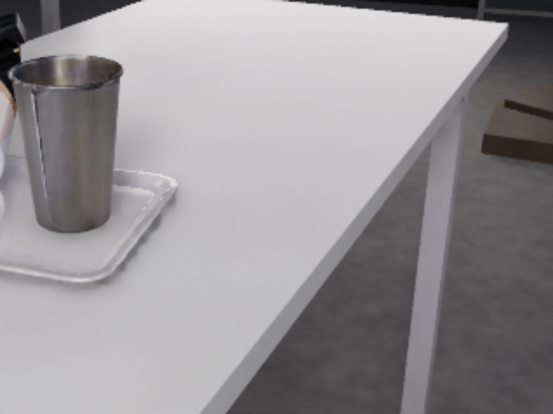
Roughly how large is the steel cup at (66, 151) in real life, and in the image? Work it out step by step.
True span ≈ 14.2 cm
Edge pixels: (66, 56), (66, 233)
Span in pixels = 233 − 56 = 177 px
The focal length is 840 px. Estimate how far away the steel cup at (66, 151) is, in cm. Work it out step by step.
Distance = focal length × true span ÷ span in pixels = 840 × 14.2 ÷ 177 = 67.4 cm
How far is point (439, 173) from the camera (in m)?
1.369
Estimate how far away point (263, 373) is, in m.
1.712
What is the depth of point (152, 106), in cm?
95.6
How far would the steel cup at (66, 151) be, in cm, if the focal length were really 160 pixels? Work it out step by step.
Distance = focal length × true span ÷ span in pixels = 160 × 14.2 ÷ 177 = 12.8 cm
